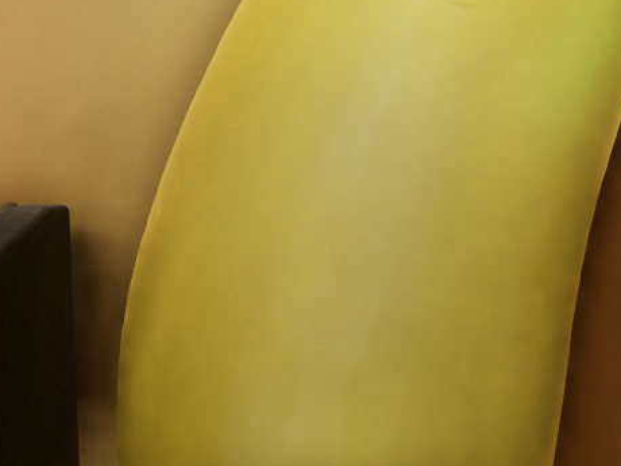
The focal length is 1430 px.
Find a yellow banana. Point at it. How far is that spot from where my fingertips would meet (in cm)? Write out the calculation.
Where the fingertips would meet: pixel (366, 338), depth ≈ 11.4 cm
Yellow banana: pixel (377, 301), depth ≈ 8.9 cm
Ahead = object depth − fingertip depth = 8.9 − 11.4 = -2.5 cm
Right of the fingertips ≈ 0.0 cm
Down from the fingertips ≈ -0.6 cm
Distance = √(ahead² + right² + down²) = √((-2.5)² + 0.0² + (-0.6)²) = 2.6 cm
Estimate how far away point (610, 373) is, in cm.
12.3
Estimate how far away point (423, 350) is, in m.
0.090
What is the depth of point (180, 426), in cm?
9.4
